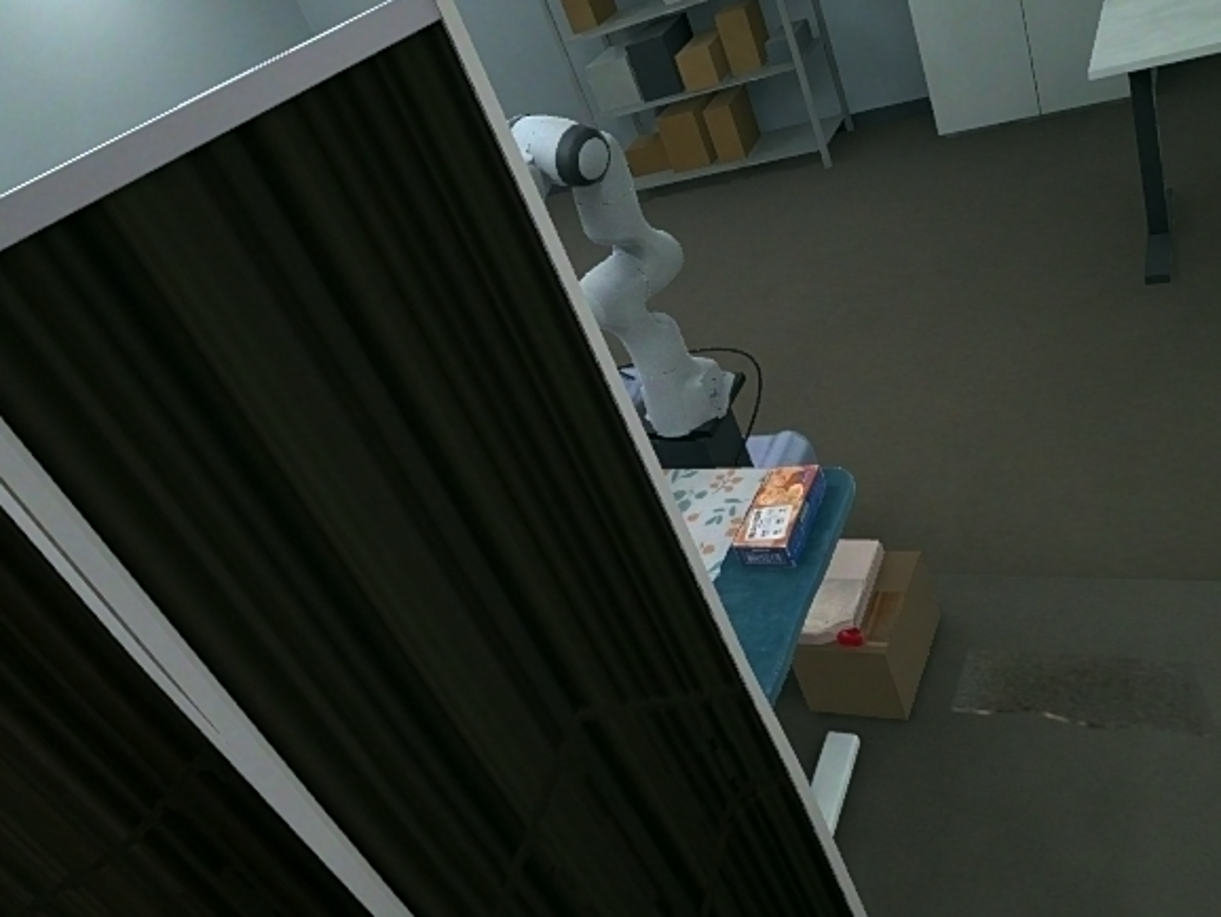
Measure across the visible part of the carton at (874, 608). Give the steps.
True size ≈ 38.2 cm
Endpoints: (842, 713), (893, 551)
Size in pixels = √((893 - 842)² + (713 - 551)²) = 170 px
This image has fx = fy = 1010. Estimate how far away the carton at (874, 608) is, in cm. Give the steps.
Distance = focal length · true size / size in pixels = 1010 · 38.2 / 170 = 227.0 cm
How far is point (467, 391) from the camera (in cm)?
95.1
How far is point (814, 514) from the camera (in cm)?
170.6
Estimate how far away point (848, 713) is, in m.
2.26
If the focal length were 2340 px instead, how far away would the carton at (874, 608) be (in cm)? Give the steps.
Distance = focal length · true size / size in pixels = 2340 · 38.2 / 170 = 525.8 cm
